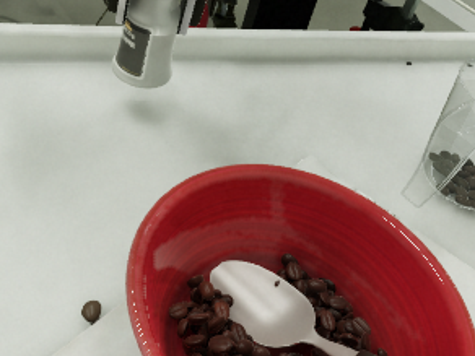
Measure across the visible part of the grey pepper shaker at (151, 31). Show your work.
True size ≈ 3.6 cm
Endpoints: (122, 28), (176, 35)
Apparent size = √((176 - 122)² + (35 - 28)²) = 54 px
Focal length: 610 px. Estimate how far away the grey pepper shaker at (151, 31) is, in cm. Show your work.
Distance = focal length · true size / apparent size = 610 · 3.6 / 54 = 40.7 cm
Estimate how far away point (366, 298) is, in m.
0.33
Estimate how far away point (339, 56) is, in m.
0.56
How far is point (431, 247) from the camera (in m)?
0.40
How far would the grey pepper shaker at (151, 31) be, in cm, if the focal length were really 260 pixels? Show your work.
Distance = focal length · true size / apparent size = 260 · 3.6 / 54 = 17.3 cm
